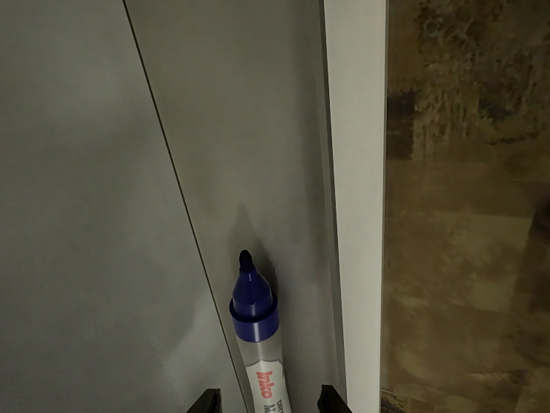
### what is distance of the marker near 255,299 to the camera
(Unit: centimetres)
roughly 10.6 centimetres

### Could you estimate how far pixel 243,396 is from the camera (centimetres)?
roughly 17.3 centimetres

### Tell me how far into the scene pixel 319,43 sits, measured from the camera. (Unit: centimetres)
roughly 6.4 centimetres

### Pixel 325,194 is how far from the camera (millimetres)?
roughly 88 millimetres

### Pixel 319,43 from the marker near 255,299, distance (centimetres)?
roughly 7.8 centimetres

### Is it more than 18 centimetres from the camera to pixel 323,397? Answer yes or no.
no

